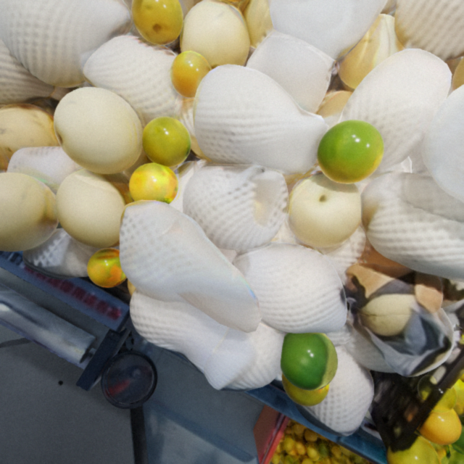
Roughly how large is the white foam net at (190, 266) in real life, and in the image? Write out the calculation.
Actual size ~ 13.7 cm
Opposite edges: (119, 231), (258, 300)
Size in the image = sqrt((258 - 119)**2 + (300 - 231)**2) = 155 px
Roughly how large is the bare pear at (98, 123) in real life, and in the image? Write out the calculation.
Actual size ~ 7.9 cm
Opposite edges: (98, 87), (98, 173)
Size in the image = 173 - 87 = 86 px
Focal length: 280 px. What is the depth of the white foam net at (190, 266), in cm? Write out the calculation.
Distance = focal length * actual size / size in the image = 280 * 13.7 / 155 = 24.7 cm
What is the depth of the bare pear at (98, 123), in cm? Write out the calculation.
Distance = focal length * actual size / size in the image = 280 * 7.9 / 86 = 25.7 cm
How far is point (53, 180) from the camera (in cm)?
32.3
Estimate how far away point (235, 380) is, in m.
0.27
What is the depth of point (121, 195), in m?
0.30
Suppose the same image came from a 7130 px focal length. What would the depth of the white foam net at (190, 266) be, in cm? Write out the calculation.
Distance = focal length * actual size / size in the image = 7130 * 13.7 / 155 = 630.2 cm
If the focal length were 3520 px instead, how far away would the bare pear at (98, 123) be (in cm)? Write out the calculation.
Distance = focal length * actual size / size in the image = 3520 * 7.9 / 86 = 323.3 cm
